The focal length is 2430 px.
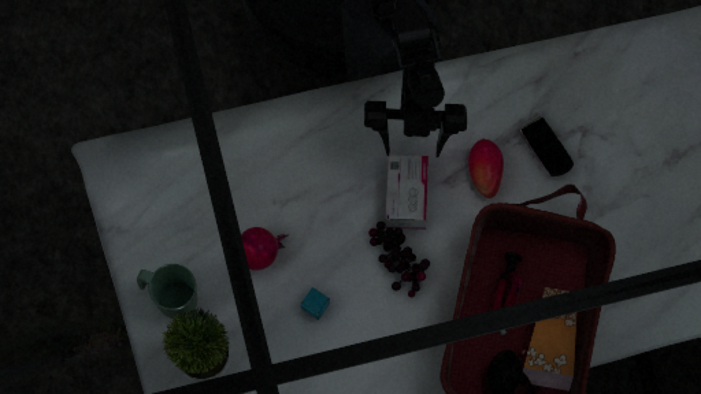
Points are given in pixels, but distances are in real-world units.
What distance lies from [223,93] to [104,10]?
0.345 m

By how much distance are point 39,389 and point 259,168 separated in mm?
931

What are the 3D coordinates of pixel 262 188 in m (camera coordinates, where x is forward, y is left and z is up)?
(4.689, 0.170, 0.017)

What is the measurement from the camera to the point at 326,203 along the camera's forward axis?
467.6 cm

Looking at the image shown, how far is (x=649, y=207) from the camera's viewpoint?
465.6cm

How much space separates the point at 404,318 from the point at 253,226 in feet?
1.118

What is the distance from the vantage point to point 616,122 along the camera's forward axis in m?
4.709

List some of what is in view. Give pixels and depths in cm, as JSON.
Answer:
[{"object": "green mug", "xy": [170, 286], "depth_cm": 463.1}, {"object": "potted plant", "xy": [207, 355], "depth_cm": 437.8}, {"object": "white paper box", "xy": [404, 184], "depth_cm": 461.7}, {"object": "orange patterned box", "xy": [546, 339], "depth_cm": 450.2}]

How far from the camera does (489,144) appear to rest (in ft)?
15.261

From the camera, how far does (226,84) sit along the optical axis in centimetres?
552.0

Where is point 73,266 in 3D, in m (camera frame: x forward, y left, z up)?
(5.403, 0.615, -0.153)

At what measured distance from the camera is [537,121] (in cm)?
468.8

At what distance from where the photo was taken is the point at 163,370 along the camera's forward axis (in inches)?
180.62

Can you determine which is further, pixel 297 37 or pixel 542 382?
pixel 297 37

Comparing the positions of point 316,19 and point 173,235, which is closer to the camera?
point 173,235

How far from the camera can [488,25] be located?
554.5cm

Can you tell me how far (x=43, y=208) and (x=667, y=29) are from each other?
151.6 cm
